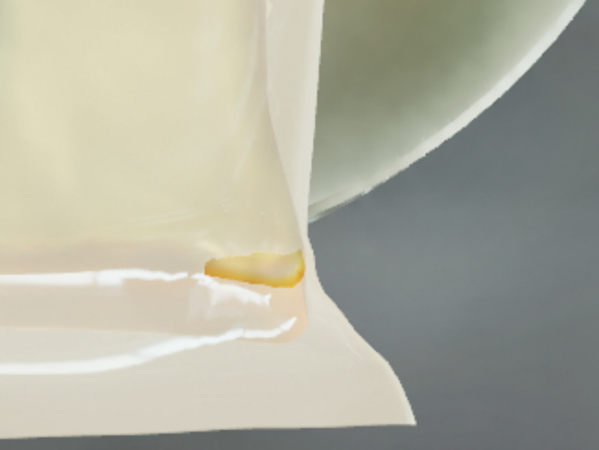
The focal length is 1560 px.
nearest to cam (point x=387, y=83|point x=596, y=225) - Point x=387, y=83
point x=408, y=47 depth (from camera) - 39.1 centimeters
Euclidean distance point x=408, y=47 to point x=513, y=260 - 8.0 centimeters
point x=493, y=415 depth value - 42.6 centimeters
point x=426, y=432 depth value - 42.3 centimeters
